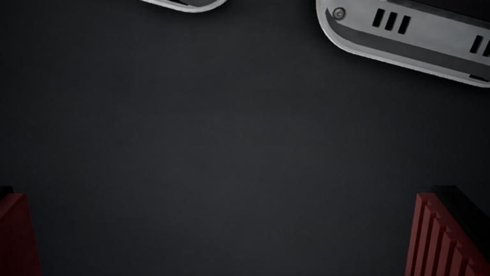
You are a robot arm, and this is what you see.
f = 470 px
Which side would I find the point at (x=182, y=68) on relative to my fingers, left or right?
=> left
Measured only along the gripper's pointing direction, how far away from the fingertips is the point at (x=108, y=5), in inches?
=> 2.3 in
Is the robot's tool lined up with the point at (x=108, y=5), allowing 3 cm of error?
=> no
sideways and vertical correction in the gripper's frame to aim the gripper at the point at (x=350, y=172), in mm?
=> right by 38 mm; down by 16 mm
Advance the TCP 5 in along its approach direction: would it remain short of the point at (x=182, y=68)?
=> no
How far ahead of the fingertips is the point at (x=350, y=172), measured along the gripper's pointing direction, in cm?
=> 5.6 cm
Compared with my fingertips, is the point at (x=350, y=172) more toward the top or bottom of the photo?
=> top
